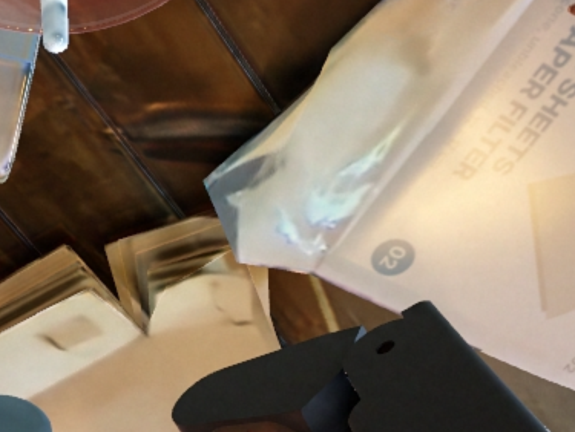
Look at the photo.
### Range to the brown packaging @ [28, 276]? I need it in millimeters. Tell me briefly.
That's 376 millimeters.

### Pick the farther one: the surface at [158, 415] or the surface at [282, 406]. Tell me briefly.
I think the surface at [158, 415].

### Quick one: the surface at [256, 380] or the surface at [433, 255], which is farther out from the camera? Tell me briefly.
The surface at [433, 255] sits farther back.

### Roughly how much farther back than the surface at [486, 368] is the surface at [431, 218]? I need it in millimeters. Tell me briefly.
Roughly 238 millimeters.

### camera to the surface at [31, 371] distance pls
I need it in millimeters. Tell me briefly.
Roughly 391 millimeters.

